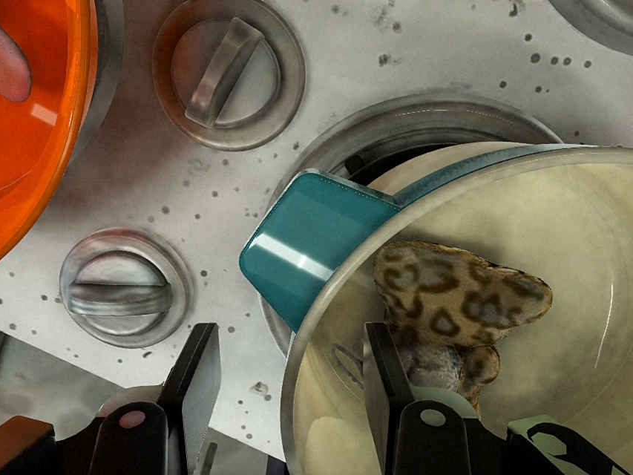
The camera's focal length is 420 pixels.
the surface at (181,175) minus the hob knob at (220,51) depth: 0.032 metres.
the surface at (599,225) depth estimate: 0.142 metres.
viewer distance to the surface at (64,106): 0.098 metres.
